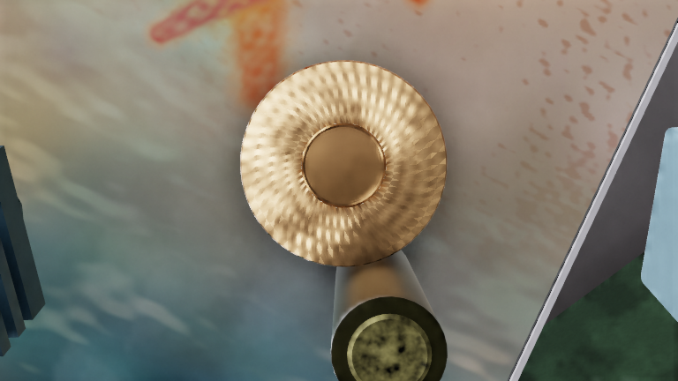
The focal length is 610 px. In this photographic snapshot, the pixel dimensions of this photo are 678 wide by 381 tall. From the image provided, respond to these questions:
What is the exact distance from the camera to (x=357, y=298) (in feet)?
0.443

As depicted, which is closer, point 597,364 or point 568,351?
point 597,364

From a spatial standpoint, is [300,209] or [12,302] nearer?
[12,302]

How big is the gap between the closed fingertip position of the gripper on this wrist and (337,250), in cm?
7.9

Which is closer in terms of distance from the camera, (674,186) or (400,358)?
(674,186)

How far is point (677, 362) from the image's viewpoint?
427mm

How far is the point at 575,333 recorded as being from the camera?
54.9 centimetres

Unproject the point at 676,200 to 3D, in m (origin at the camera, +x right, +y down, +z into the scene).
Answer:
(0.042, 0.001, 0.075)

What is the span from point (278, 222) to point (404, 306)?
0.046 m

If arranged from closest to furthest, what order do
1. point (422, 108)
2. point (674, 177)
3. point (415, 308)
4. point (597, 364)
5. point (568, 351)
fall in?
point (674, 177) → point (415, 308) → point (422, 108) → point (597, 364) → point (568, 351)

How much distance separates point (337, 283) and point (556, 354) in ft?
1.419

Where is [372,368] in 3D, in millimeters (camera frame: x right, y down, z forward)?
(7, 38, 130)

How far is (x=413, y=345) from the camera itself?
0.129 m

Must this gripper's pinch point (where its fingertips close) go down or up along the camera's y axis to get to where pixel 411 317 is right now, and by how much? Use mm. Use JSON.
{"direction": "down", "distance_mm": 23}

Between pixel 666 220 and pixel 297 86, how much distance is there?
9.9 cm

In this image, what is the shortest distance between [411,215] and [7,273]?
10.2 cm

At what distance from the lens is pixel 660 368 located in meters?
0.434

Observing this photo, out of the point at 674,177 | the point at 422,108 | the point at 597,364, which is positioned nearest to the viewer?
the point at 674,177

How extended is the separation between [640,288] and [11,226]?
562mm

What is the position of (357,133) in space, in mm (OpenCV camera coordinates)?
(5, -15, 157)

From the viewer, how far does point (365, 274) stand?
0.152 m

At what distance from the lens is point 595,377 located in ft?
1.556

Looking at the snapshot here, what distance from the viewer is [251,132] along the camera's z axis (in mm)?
158

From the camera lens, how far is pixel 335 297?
6.32 inches

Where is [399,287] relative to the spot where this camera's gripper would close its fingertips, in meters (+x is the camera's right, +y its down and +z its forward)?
(0.015, 0.018, 0.056)

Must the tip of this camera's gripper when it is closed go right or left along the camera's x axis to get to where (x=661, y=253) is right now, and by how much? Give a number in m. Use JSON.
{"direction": "right", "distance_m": 0.043}

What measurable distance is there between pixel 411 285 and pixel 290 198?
0.039 metres
